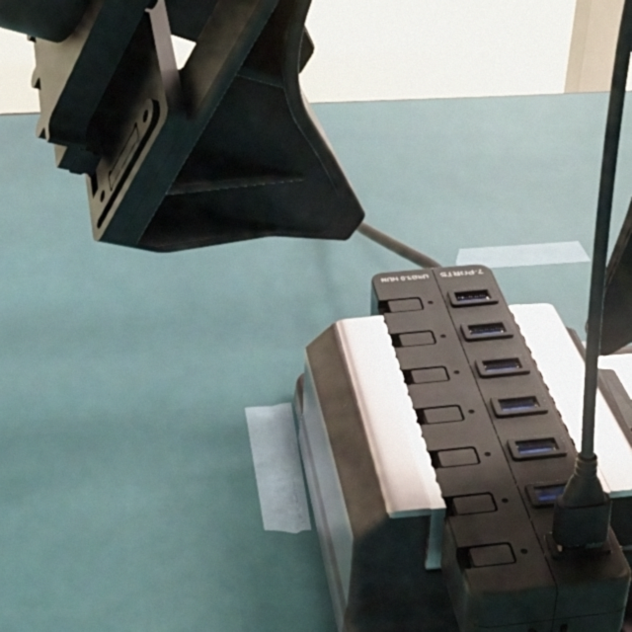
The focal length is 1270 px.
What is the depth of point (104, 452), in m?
0.476
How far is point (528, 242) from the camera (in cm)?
60.7
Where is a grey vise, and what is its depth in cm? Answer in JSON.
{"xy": [377, 454], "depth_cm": 39.2}
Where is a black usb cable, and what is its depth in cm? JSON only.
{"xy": [601, 256], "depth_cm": 31.9}
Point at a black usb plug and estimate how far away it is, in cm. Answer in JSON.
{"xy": [592, 509], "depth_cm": 34.9}
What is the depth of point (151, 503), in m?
0.454
